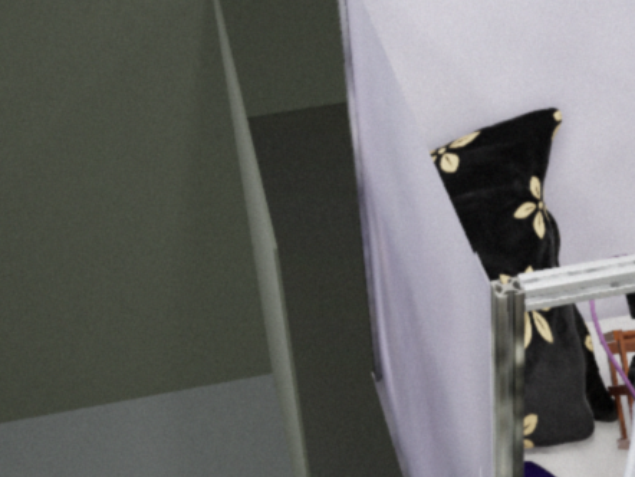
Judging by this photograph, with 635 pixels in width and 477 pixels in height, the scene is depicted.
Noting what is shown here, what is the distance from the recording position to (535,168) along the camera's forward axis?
232.4 cm

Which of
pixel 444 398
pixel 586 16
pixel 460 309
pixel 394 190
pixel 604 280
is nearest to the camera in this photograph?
pixel 604 280

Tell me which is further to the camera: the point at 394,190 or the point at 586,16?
the point at 586,16

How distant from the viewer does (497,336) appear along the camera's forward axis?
1.275 meters

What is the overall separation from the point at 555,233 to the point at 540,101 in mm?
263

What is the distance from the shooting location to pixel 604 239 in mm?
2573

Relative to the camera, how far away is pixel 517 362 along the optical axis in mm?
1298

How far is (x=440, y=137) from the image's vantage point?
237.0cm

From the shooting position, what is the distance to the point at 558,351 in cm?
226.8

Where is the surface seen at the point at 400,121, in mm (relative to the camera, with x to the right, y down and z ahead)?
(119, -168, 1729)

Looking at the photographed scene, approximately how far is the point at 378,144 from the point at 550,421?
67.1cm

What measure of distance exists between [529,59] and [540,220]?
31.1 centimetres

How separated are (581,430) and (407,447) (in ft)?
1.113

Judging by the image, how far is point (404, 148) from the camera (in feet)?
5.673

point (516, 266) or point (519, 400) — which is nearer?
point (519, 400)

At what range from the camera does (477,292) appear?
133.8cm

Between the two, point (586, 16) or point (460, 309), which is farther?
point (586, 16)

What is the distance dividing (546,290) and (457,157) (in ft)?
3.507

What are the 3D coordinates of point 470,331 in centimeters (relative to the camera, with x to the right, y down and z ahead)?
(18.2, 11.0, 142.3)

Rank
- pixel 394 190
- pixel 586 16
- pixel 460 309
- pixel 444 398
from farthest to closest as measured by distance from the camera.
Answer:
1. pixel 586 16
2. pixel 394 190
3. pixel 444 398
4. pixel 460 309

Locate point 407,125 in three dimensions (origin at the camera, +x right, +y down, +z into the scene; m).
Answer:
(0.124, -0.156, 1.666)

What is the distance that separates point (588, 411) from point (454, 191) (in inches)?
19.67

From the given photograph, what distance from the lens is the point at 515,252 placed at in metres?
2.300
